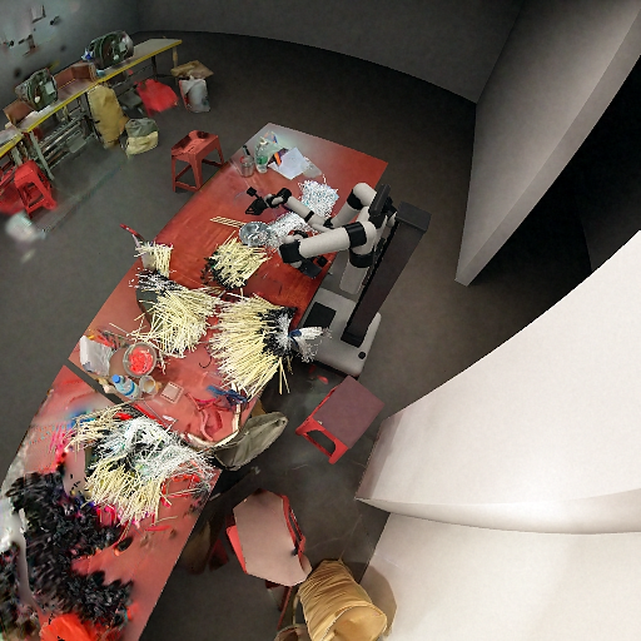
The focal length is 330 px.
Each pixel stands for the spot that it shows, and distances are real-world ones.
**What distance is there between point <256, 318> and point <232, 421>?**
44.9 centimeters

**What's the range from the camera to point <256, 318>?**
142.8 centimeters

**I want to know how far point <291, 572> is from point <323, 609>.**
22.9 centimeters

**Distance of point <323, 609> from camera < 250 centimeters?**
yep

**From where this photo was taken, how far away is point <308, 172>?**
201.9 centimeters

